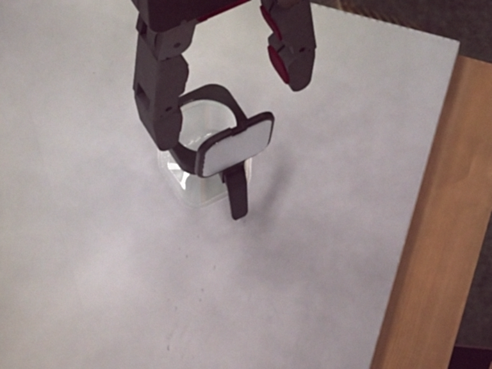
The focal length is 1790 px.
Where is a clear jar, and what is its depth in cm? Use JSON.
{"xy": [208, 166], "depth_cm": 152.0}
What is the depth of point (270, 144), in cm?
166.4
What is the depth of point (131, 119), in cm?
167.5
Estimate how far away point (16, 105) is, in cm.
168.1
